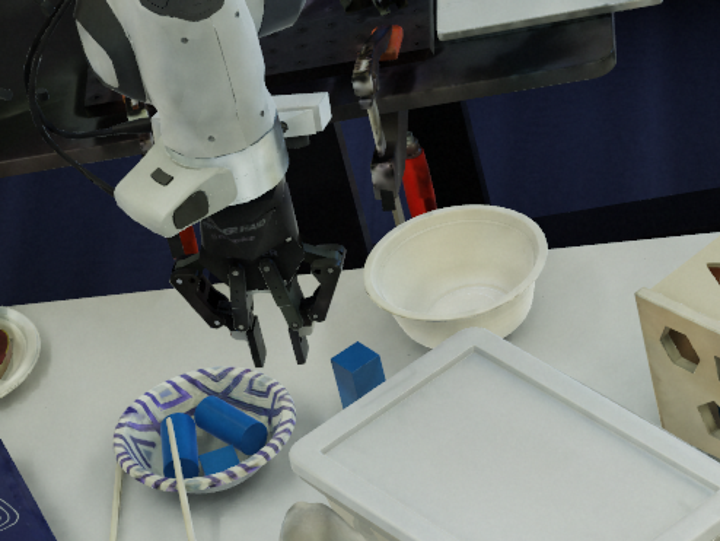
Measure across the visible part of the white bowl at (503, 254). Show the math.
Physical span ≈ 15.1 cm
Edges: (364, 288), (544, 262)
Span in the image = √((544 - 364)² + (288 - 262)²) = 182 px
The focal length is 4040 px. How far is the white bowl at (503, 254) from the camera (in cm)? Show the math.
Depth = focal length · physical span / span in the image = 4040 · 15.1 / 182 = 335.2 cm
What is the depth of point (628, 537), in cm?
294.8
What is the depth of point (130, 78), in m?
2.971
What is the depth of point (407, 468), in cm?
305.5
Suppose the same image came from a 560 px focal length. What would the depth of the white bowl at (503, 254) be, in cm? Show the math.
Depth = focal length · physical span / span in the image = 560 · 15.1 / 182 = 46.5 cm
